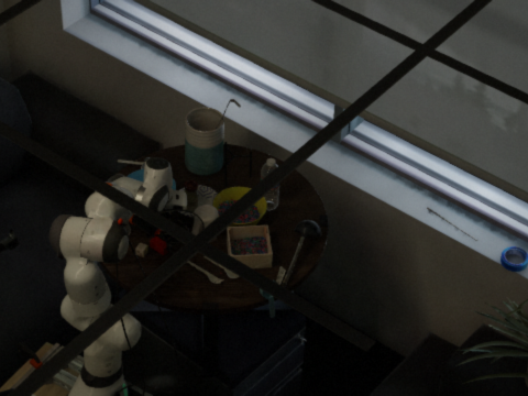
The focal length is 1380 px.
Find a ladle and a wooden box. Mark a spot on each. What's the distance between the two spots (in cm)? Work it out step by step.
Ladle: pixel (305, 229), depth: about 439.1 cm
Wooden box: pixel (255, 262), depth: about 432.4 cm
Difference across the image: about 18.5 cm
Depth difference = 439.1 - 432.4 = 6.7 cm
Distance = sqrt(difference across the image^2 + depth difference^2) = sqrt(18.5^2 + 6.7^2) = 19.7 cm
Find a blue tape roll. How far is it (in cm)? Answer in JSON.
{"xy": [506, 264], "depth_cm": 466.9}
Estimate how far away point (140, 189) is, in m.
4.075
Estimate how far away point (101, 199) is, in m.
3.755
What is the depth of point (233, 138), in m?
5.215
